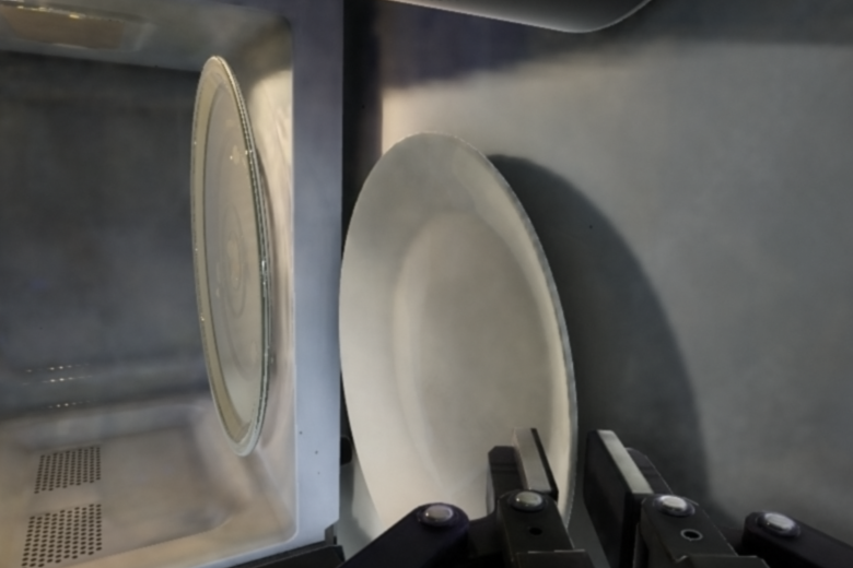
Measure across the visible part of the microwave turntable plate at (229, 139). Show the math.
True span: about 24.7 cm
Edges: (217, 55), (245, 455)
Span in the image = sqrt((245 - 217)^2 + (455 - 55)^2) = 401 px
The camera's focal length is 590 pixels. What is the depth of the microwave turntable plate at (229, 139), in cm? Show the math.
Distance from the camera = focal length * true span / span in the image = 590 * 24.7 / 401 = 36.3 cm
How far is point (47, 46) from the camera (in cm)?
40.7
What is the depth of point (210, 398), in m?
0.537
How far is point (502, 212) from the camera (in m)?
0.200
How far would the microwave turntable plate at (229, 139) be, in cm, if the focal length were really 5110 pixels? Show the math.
Distance from the camera = focal length * true span / span in the image = 5110 * 24.7 / 401 = 314.8 cm
